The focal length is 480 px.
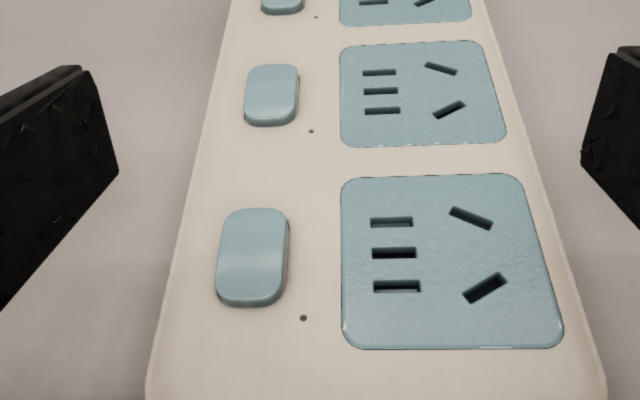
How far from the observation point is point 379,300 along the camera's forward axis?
0.254 feet

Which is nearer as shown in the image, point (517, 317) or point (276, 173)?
point (517, 317)

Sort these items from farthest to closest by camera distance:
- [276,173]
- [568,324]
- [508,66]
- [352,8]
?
[508,66] > [352,8] > [276,173] > [568,324]

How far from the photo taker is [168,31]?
17.6 centimetres

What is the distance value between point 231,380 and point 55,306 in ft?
0.210

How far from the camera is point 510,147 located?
94 millimetres

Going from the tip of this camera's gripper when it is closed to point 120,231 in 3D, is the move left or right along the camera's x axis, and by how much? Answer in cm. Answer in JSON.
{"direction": "left", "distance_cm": 5.6}

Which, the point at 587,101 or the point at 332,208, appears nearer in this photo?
the point at 332,208

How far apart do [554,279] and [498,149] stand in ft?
0.094

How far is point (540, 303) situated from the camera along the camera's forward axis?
0.075 m

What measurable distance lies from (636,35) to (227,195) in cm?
14.6

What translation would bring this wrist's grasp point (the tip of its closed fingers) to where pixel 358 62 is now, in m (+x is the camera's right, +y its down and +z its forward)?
(0.005, -0.016, 0.020)

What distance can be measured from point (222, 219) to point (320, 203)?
18 mm

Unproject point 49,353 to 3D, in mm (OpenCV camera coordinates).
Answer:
(-60, 34, 106)

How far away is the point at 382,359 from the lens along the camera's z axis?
7.2 cm

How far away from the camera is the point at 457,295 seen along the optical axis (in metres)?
0.077

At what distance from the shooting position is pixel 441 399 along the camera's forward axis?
0.068m

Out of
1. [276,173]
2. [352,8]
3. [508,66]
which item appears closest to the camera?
[276,173]

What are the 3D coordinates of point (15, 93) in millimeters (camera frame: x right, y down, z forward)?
(-49, -17, 77)

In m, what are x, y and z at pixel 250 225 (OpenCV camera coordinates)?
(-0.012, 0.005, 0.085)

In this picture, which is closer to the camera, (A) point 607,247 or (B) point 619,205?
(B) point 619,205

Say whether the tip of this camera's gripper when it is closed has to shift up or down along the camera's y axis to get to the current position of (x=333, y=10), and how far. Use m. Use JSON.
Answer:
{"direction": "up", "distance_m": 0.034}

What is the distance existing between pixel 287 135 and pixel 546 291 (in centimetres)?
5.7

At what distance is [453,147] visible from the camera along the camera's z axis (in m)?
0.096

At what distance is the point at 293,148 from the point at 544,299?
54 mm

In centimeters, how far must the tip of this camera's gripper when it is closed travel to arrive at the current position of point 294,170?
1.4

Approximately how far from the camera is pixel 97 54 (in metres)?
0.171
